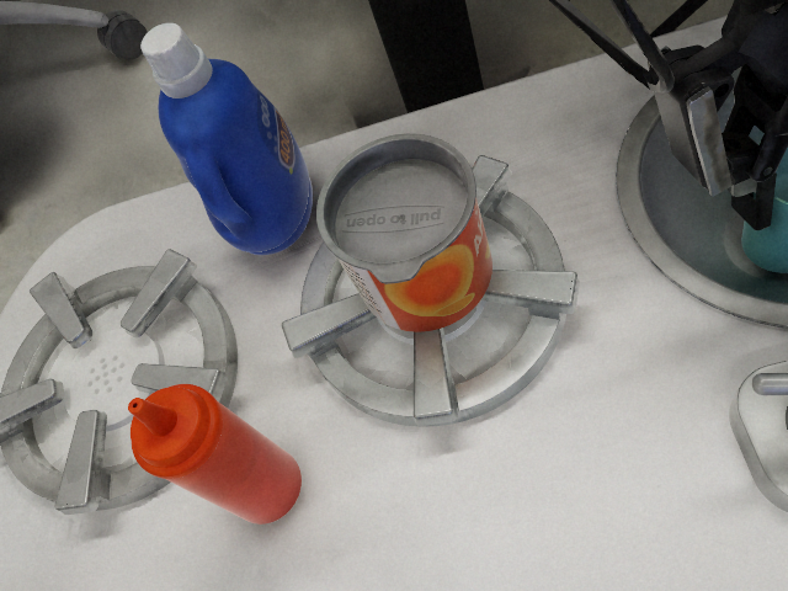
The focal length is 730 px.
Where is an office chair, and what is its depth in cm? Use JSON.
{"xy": [127, 41], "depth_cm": 120.9}
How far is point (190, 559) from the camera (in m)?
0.331
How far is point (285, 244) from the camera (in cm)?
39.1
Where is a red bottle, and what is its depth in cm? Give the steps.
Position in the image: (241, 484)
Opposite edges: (192, 493), (232, 411)
Size in the image = sqrt((232 - 192)^2 + (493 - 411)^2) = 91 px
Physical size ≈ 3.4 cm
Depth = focal length * physical size / size in the image = 730 * 3.4 / 91 = 27.3 cm
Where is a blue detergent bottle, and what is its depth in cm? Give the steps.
Position in the image: (261, 156)
Opposite edges: (191, 184), (290, 130)
Size in the image = sqrt((290 - 191)^2 + (184 - 130)^2) = 113 px
Physical size ≈ 5.9 cm
Depth = focal length * physical size / size in the image = 730 * 5.9 / 113 = 38.1 cm
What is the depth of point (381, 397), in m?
0.332
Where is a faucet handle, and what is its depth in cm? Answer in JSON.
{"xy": [775, 385], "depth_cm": 24.3}
